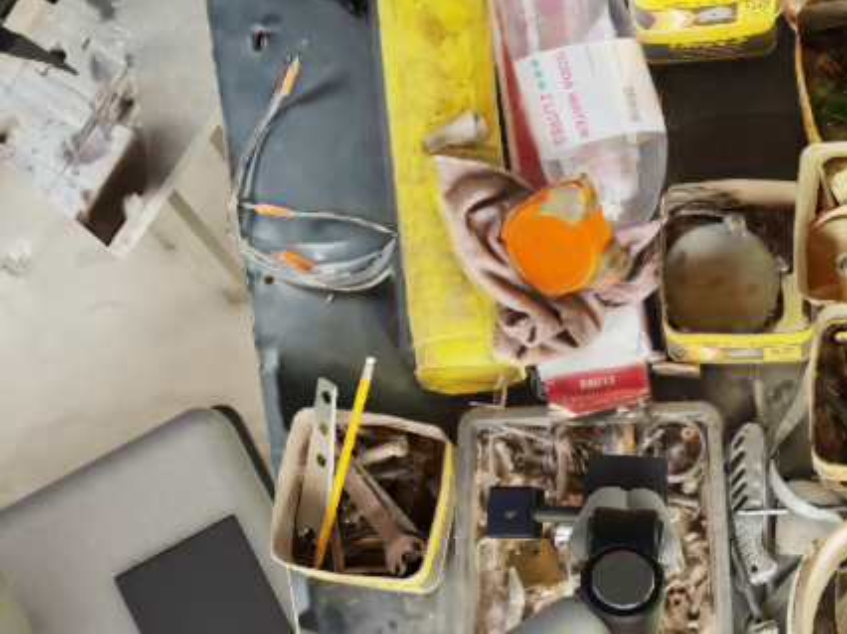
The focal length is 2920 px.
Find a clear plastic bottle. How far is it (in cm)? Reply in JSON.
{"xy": [601, 134], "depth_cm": 242.4}
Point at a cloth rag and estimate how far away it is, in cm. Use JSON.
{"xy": [480, 187], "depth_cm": 245.5}
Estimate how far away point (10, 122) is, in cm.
296.3
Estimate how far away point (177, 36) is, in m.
2.975
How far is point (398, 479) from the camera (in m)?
2.467
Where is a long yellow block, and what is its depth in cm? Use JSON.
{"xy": [436, 8], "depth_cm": 251.4}
